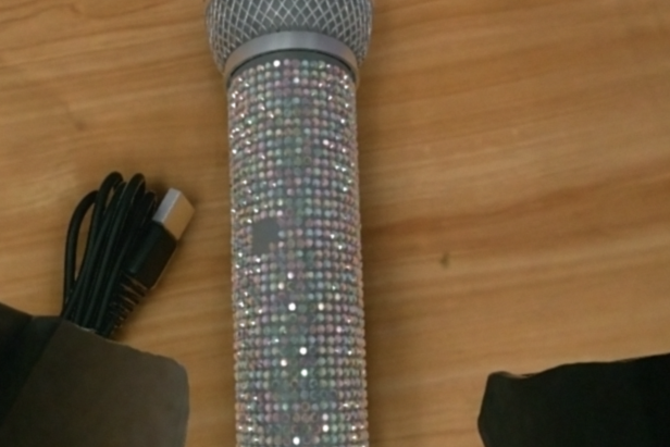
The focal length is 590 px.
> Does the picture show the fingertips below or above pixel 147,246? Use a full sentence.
The fingertips appear below pixel 147,246 in the picture.
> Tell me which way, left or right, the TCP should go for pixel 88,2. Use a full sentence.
In this image, pixel 88,2 sits on the gripper's left.
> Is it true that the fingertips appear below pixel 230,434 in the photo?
No.
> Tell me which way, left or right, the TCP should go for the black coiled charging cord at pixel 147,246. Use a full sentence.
In this image, the black coiled charging cord at pixel 147,246 sits on the gripper's left.
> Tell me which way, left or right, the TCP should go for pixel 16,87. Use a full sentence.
In this image, pixel 16,87 sits on the gripper's left.
